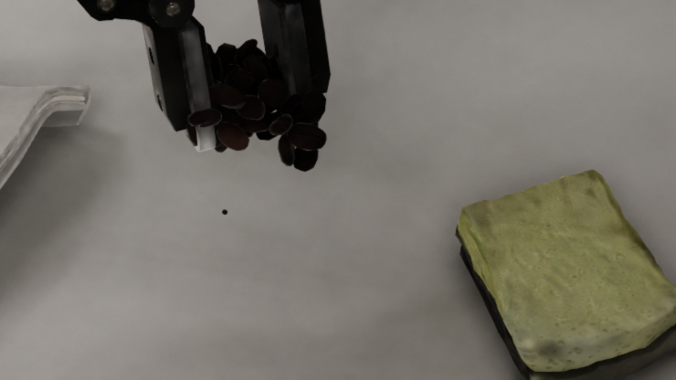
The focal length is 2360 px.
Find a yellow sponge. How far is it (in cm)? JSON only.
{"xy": [621, 319], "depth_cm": 68.8}
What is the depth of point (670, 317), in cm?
69.5
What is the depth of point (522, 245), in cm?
70.7
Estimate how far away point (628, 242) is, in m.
0.709
